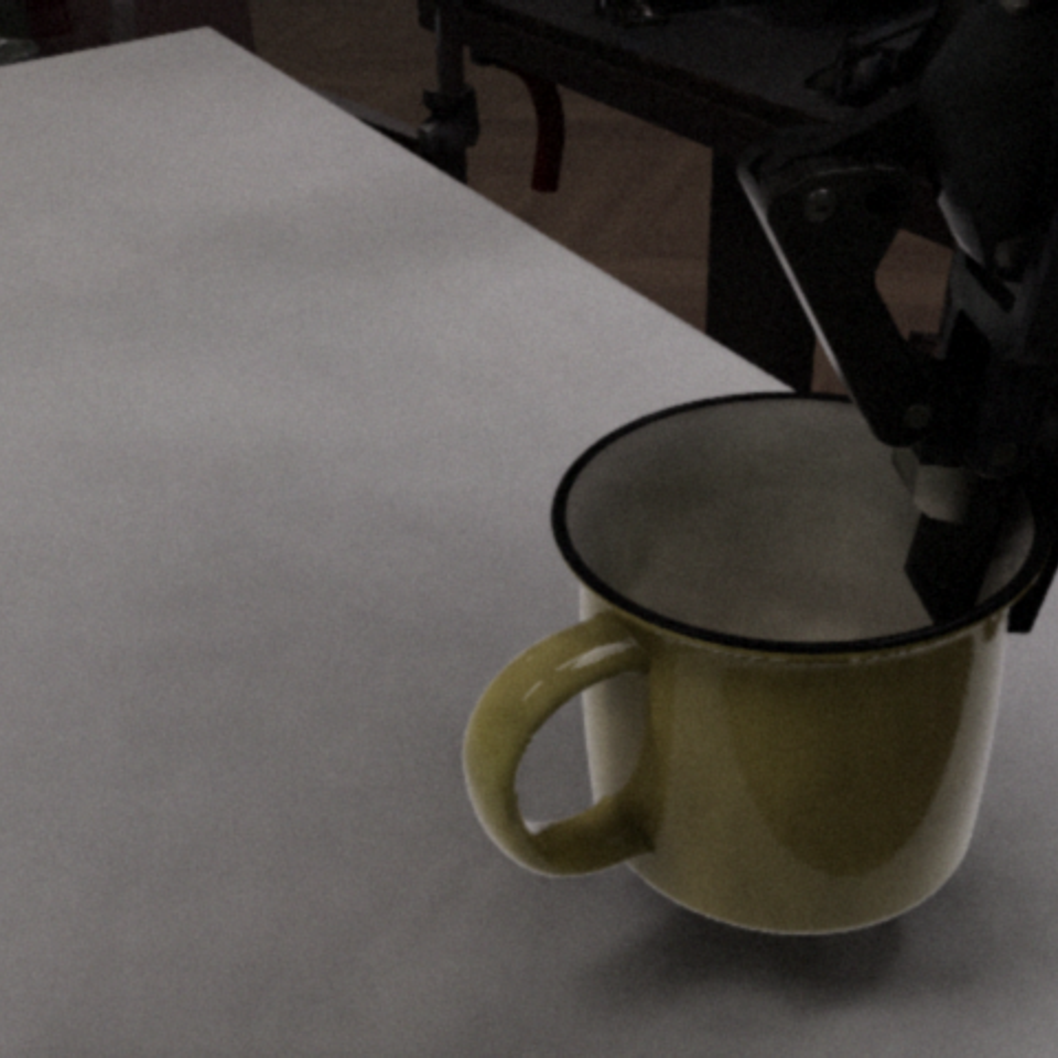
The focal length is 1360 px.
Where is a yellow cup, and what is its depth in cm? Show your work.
Pixel: (794, 534)
Endpoints: (684, 905), (826, 392)
Size in the image = √((826 − 684)² + (905 − 392)²) = 532 px
Actual size ≈ 12.0 cm
Depth = focal length × actual size / size in the image = 1360 × 12.0 / 532 = 30.7 cm
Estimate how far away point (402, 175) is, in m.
0.84
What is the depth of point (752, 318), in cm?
85.6
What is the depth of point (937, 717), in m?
0.26
